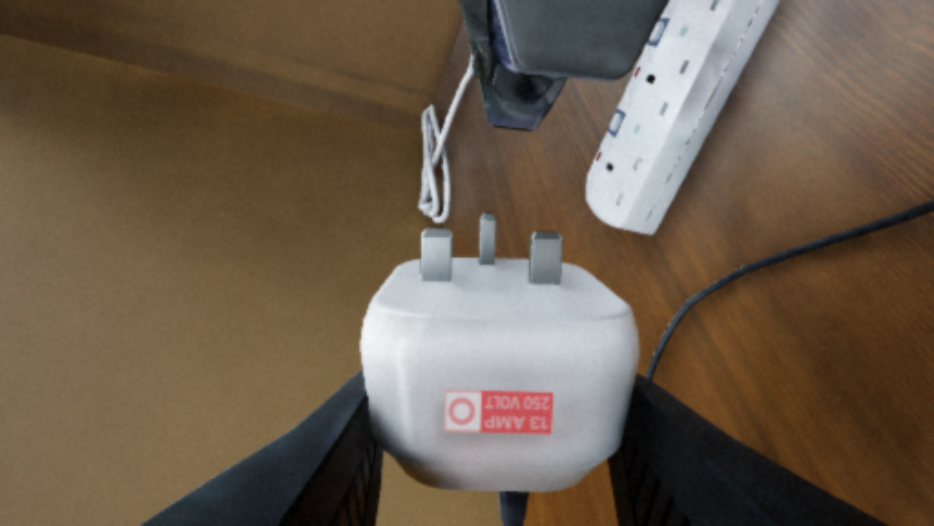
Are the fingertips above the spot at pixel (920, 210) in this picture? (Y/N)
N.

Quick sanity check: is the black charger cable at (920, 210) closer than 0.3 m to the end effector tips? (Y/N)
Y

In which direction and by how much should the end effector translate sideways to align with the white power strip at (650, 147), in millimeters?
Approximately 94 mm right.

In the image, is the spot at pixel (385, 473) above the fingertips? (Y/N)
N.

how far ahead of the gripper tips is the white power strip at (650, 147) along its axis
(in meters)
0.194 m ahead.

